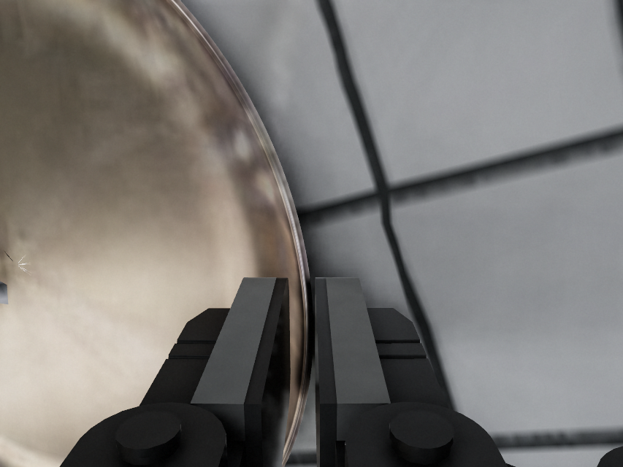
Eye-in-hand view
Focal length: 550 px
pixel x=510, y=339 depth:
8.9cm
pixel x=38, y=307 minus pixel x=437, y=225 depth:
3.1cm
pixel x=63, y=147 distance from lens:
10.5cm
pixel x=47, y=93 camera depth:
10.3cm
